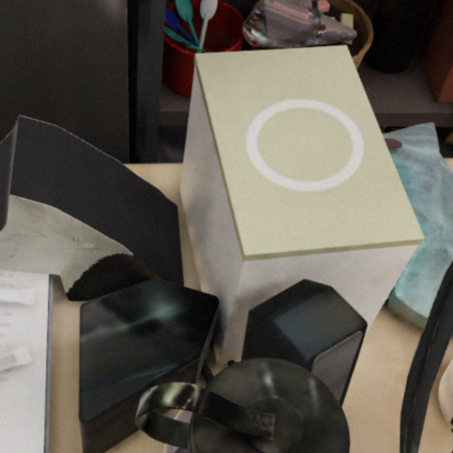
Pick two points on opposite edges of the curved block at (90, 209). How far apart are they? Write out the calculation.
Real span ~ 9.8 cm
Opposite edges: (60, 276), (114, 158)
Apparent span = sqrt((114 - 60)**2 + (276 - 158)**2) = 130 px
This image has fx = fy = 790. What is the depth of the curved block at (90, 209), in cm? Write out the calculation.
Depth = focal length * real span / apparent span = 790 * 9.8 / 130 = 59.6 cm
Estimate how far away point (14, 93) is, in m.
0.959
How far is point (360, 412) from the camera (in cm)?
57.0
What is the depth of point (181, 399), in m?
0.326
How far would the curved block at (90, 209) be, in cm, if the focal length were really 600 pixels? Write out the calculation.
Depth = focal length * real span / apparent span = 600 * 9.8 / 130 = 45.2 cm
